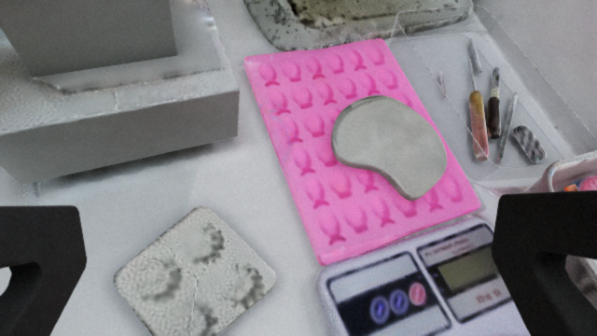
Up or down in my own frame, to aim at the light grey square mold near <168, 293>? Return JSON. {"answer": "down"}
I'd like to know the vertical offset, gripper frame, from my fingers' line to the spot at pixel <223, 304>. Measure in m. Return JSON. Count down as positive. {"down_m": 0.116}
Next target the spot at pixel <45, 96>: what gripper-frame move gets the fingertips there in m? Return JSON. Use signs: + is right and down and forward. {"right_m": -0.140, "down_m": -0.013, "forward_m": 0.148}
What's the distance between the gripper's fingertips and the grey kidney-shaped slab near <419, 159> in m? Return JSON. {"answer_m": 0.253}
